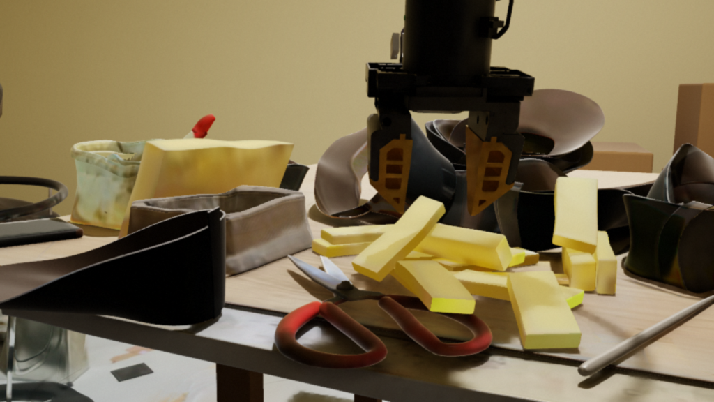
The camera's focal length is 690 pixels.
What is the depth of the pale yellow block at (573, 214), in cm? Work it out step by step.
Real size ~ 3.3 cm
Opposite edges: (555, 214), (597, 216)
Size in pixels = sqrt((597 - 555)**2 + (216 - 214)**2) = 42 px
Depth = focal length * real size / size in pixels = 690 * 3.3 / 42 = 54.2 cm
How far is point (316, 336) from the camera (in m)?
0.42
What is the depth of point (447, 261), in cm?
55.0
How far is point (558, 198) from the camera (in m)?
0.57
